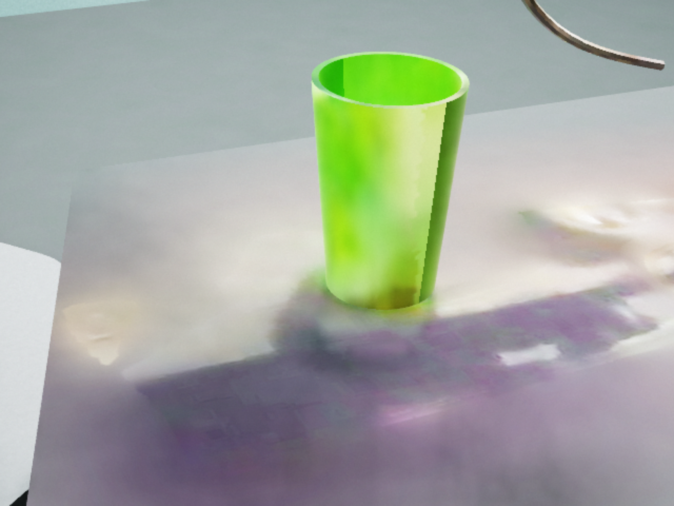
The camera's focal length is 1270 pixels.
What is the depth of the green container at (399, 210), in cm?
73.8
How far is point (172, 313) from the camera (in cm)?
72.7
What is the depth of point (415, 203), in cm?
70.5
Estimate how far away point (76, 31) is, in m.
1.884
